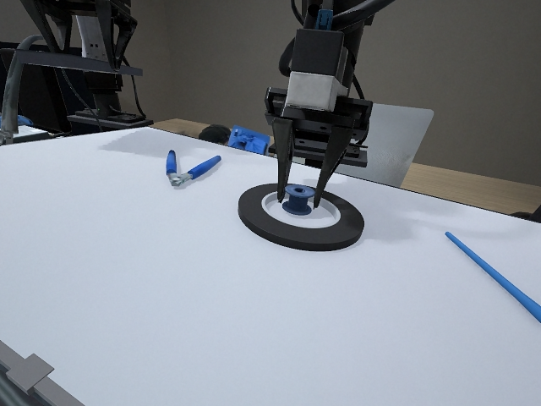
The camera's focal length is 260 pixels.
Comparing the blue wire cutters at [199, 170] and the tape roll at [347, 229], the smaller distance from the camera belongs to the tape roll.
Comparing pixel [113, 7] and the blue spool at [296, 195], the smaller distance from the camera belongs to the blue spool at [296, 195].
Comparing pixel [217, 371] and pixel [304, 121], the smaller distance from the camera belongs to pixel [217, 371].
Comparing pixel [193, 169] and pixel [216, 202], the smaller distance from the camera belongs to pixel [216, 202].
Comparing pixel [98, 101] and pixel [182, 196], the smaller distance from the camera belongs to pixel [182, 196].
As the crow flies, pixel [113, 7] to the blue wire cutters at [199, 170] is twenty-three centimetres.
